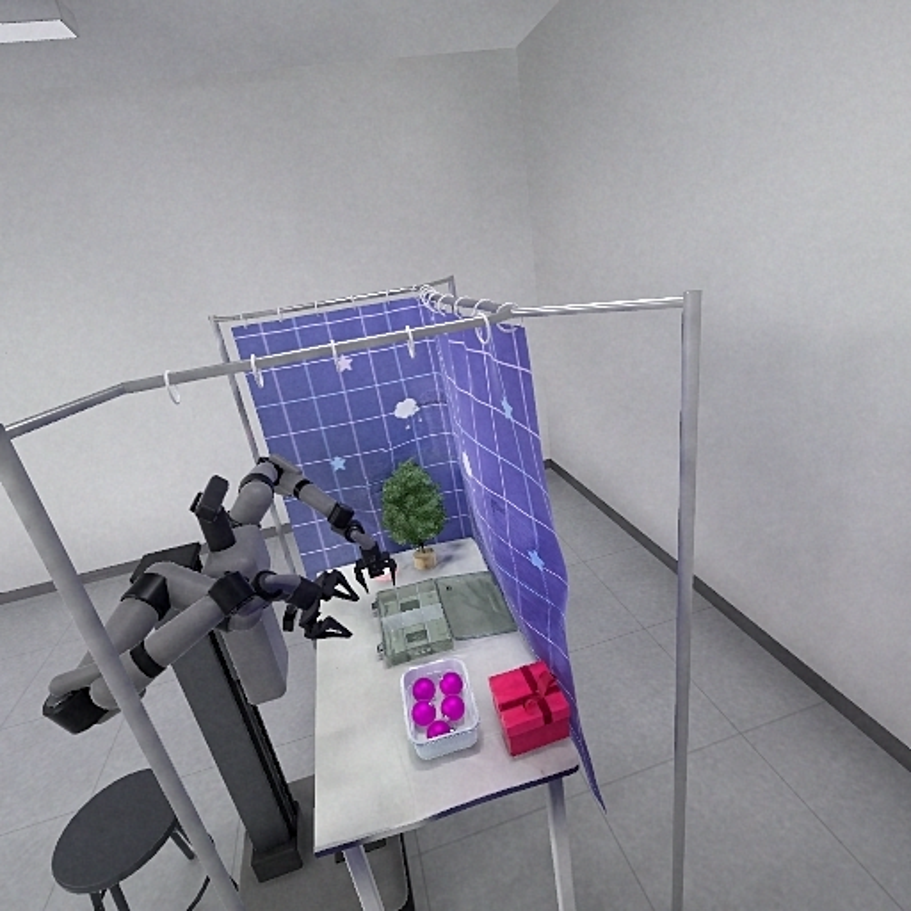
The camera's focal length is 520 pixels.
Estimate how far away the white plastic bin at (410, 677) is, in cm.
123.0
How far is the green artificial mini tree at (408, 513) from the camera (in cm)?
176.3
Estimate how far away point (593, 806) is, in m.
1.727
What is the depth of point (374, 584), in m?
1.784
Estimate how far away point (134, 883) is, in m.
1.715
